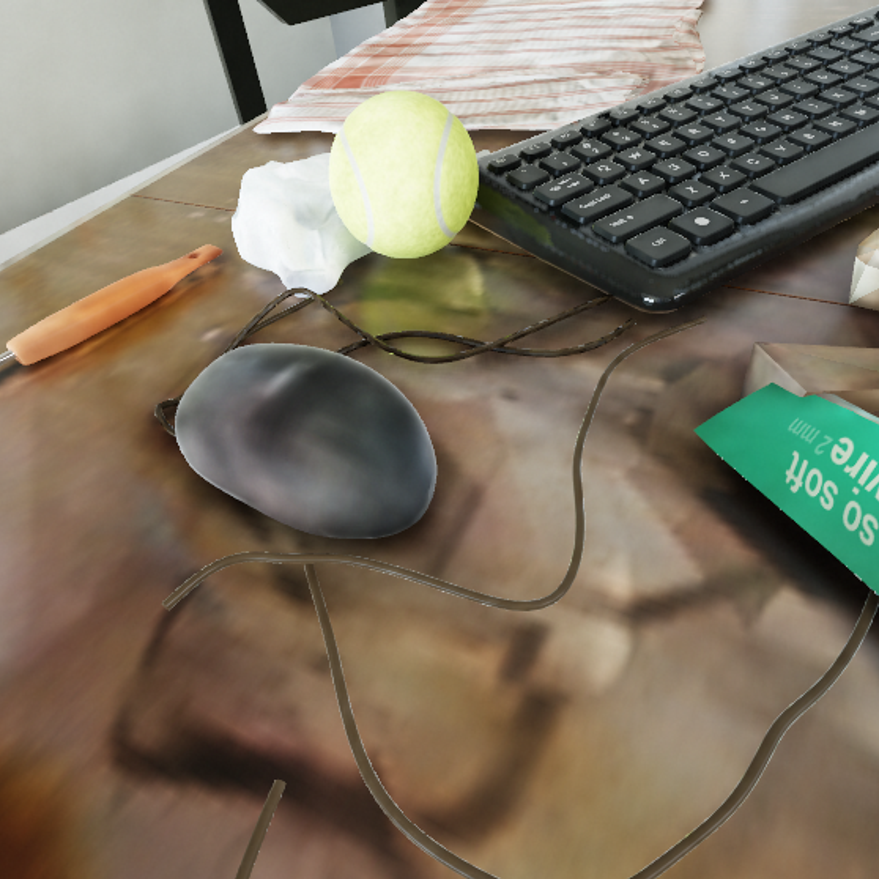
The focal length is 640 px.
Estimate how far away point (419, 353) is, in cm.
24.8
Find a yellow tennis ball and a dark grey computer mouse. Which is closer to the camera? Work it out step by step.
Yellow tennis ball: at (385, 172), depth ≈ 25.1 cm
Dark grey computer mouse: at (318, 445), depth ≈ 17.6 cm
Compare the depths: 17.6 < 25.1
Answer: dark grey computer mouse
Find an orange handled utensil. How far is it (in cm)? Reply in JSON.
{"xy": [148, 287], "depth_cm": 29.0}
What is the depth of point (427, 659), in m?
0.160
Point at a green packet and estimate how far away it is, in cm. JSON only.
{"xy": [864, 503], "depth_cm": 15.6}
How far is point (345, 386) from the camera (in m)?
0.187
